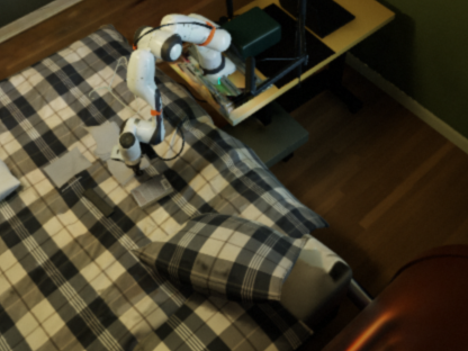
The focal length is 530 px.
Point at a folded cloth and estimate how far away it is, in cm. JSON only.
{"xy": [59, 172], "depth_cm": 257.3}
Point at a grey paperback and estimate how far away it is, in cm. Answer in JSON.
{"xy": [153, 190], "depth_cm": 247.7}
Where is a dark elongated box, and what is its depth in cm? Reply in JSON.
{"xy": [95, 199], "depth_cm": 246.1}
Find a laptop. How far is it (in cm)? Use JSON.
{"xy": [320, 10], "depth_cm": 294.0}
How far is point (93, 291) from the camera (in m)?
2.185
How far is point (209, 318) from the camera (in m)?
2.056
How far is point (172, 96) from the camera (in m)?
2.851
